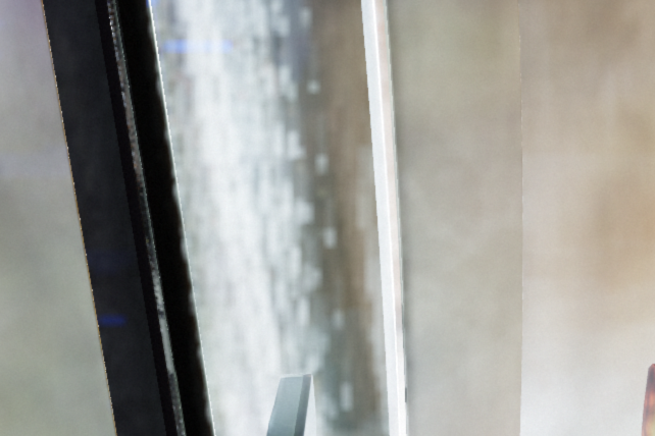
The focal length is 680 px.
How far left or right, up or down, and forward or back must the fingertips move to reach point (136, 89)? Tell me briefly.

Shift 9.3 cm left, 7.3 cm up and 6.5 cm forward.

